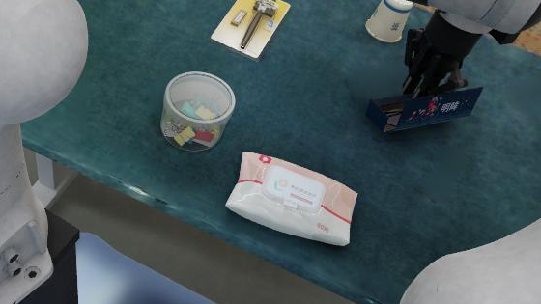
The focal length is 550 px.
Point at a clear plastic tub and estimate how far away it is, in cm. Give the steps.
Pixel: (195, 141)
Opposite edges: (160, 123), (219, 140)
Apparent size = √((219 - 160)² + (140 - 123)²) = 61 px
Real size ≈ 8.7 cm
Depth = focal length × real size / apparent size = 550 × 8.7 / 61 = 78.4 cm
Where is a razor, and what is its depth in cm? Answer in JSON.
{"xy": [245, 30], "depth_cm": 94.6}
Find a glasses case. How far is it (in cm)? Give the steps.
Pixel: (453, 105)
Opposite edges: (369, 117), (477, 100)
Apparent size = √((477 - 369)² + (117 - 100)²) = 109 px
Real size ≈ 17.3 cm
Depth = focal length × real size / apparent size = 550 × 17.3 / 109 = 87.3 cm
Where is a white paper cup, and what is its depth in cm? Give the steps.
Pixel: (391, 5)
Opposite edges: (377, 6), (404, 25)
Apparent size = √((404 - 377)² + (25 - 6)²) = 33 px
Real size ≈ 6.2 cm
Depth = focal length × real size / apparent size = 550 × 6.2 / 33 = 103.3 cm
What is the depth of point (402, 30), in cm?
104.6
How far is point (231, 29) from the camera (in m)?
0.964
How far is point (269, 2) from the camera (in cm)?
103.3
